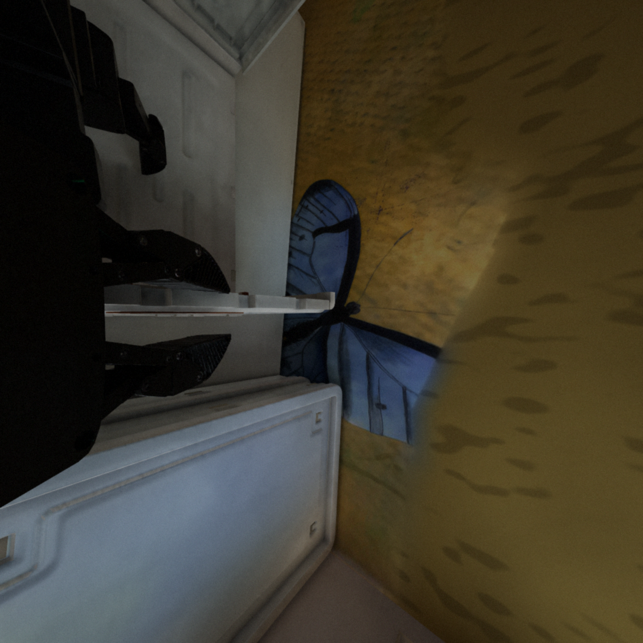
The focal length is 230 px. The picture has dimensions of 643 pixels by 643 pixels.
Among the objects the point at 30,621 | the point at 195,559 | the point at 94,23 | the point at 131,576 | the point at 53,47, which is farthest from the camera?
the point at 94,23

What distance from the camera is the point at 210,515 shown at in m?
0.289

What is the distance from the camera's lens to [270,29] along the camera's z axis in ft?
1.214

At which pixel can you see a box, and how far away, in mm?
(201, 397), 352 mm

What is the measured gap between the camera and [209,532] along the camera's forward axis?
0.288 meters

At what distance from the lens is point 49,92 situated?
141mm

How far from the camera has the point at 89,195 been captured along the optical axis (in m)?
0.063

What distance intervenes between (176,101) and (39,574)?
0.591 metres

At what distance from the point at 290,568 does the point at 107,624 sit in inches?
11.36

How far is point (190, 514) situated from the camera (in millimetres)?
269

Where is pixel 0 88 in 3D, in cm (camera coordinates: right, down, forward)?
(-18.6, -13.5, 13.1)

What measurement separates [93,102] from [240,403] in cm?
34.9

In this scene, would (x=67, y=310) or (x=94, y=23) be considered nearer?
(x=67, y=310)

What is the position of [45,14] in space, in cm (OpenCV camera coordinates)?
(-14.1, -15.7, 11.6)

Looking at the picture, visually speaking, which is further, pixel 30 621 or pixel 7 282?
pixel 30 621

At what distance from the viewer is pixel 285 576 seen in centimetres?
39.6

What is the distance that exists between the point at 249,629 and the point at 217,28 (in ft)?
3.083

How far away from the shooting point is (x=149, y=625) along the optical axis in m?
0.240
